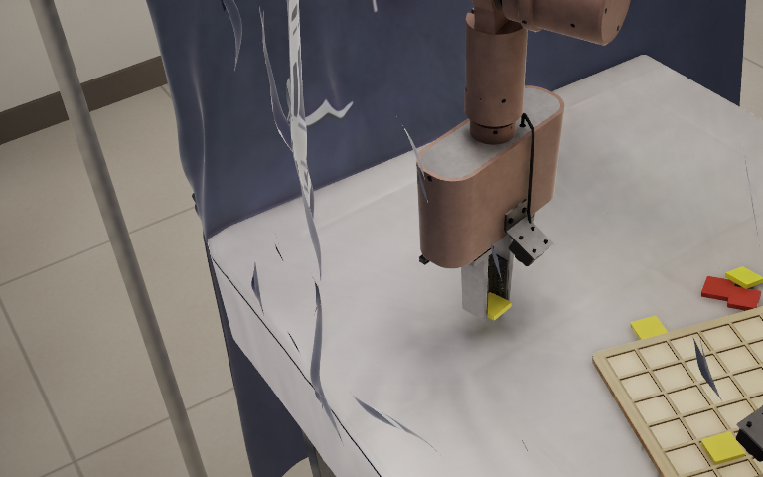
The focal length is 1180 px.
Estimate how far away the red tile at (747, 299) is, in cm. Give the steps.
Actual size ≈ 2.6 cm
Endpoints: (729, 296), (758, 301)
Apparent size = √((758 − 729)² + (301 − 296)²) = 29 px
Distance = focal length × actual size / apparent size = 1180 × 2.6 / 29 = 105.8 cm
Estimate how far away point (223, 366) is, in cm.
220.8
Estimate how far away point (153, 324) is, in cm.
137.3
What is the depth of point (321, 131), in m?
1.26
